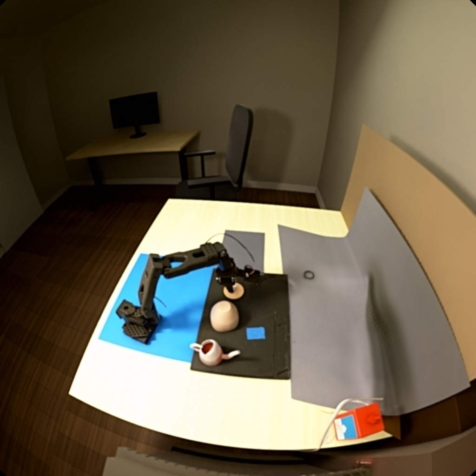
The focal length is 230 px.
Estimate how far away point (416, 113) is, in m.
0.723
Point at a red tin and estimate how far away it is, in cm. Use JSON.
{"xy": [366, 423], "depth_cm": 29.3}
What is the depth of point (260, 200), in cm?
254.2
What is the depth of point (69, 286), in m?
1.540
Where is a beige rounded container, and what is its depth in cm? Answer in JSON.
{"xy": [221, 319], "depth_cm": 57.3}
